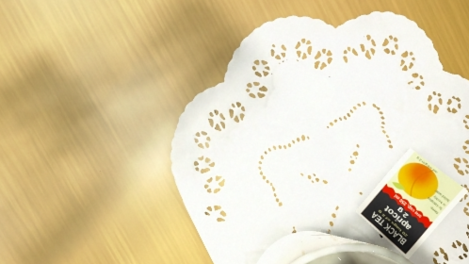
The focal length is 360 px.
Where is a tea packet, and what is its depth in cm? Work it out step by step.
Pixel: (415, 184)
Edges: (381, 234), (438, 169)
Apparent span = √((438 - 381)² + (234 - 169)²) = 86 px
True span ≈ 6.4 cm
Distance from the camera = focal length × true span / apparent span = 360 × 6.4 / 86 = 26.8 cm
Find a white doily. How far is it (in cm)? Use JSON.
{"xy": [247, 229], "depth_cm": 25.1}
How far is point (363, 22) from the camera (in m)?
0.253
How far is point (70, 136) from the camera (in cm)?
23.6
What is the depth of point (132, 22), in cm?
23.7
